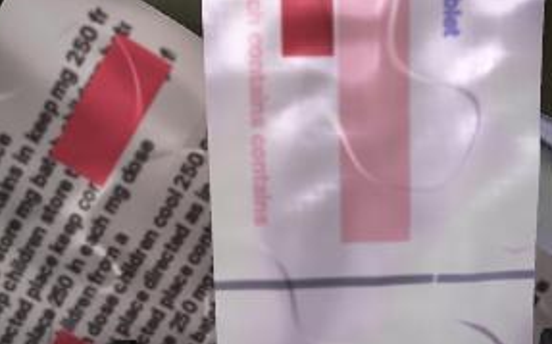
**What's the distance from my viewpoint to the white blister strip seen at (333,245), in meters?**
0.109 m

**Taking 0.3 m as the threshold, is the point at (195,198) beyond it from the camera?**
no

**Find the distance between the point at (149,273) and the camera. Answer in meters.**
0.121 m

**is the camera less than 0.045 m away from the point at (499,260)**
no

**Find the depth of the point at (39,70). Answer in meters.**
0.113 m

